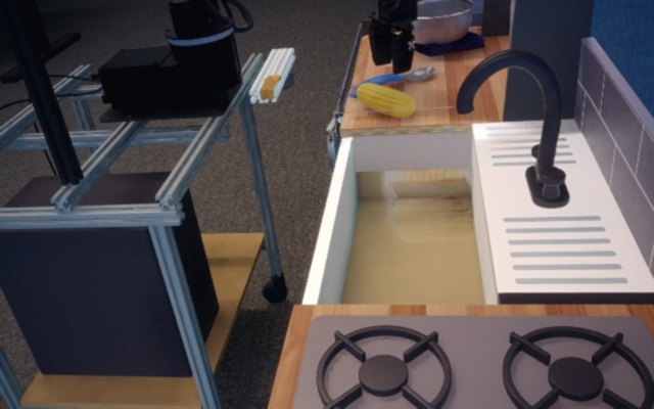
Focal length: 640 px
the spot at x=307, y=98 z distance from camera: 91 inches
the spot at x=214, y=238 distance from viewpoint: 50 inches
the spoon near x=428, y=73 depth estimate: 36 inches
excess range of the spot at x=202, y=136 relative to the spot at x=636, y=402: 18 inches
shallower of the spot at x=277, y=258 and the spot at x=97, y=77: the spot at x=97, y=77
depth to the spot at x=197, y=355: 33 inches
